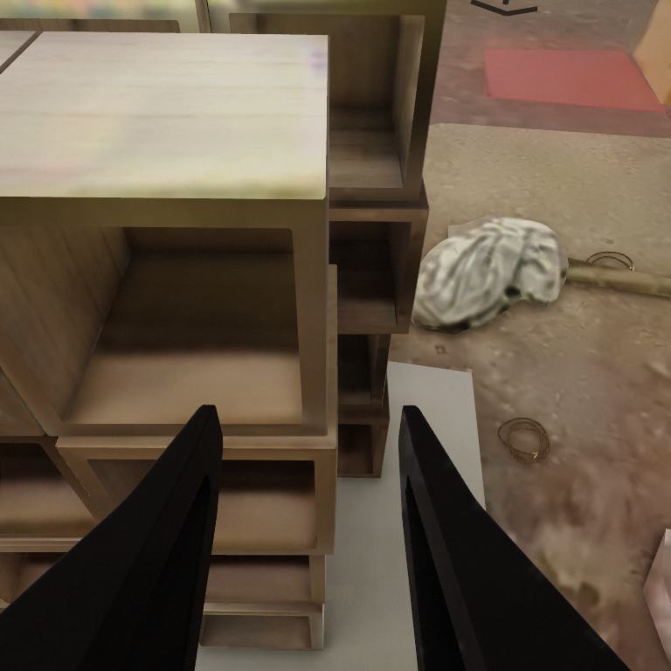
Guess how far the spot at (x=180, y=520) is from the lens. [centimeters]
9.6 cm.
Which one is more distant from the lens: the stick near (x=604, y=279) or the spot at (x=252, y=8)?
The stick near (x=604, y=279).
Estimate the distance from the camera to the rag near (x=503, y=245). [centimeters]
63.0 cm.
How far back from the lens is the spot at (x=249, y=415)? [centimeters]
16.5 cm.
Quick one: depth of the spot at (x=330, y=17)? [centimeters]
27.1 cm.
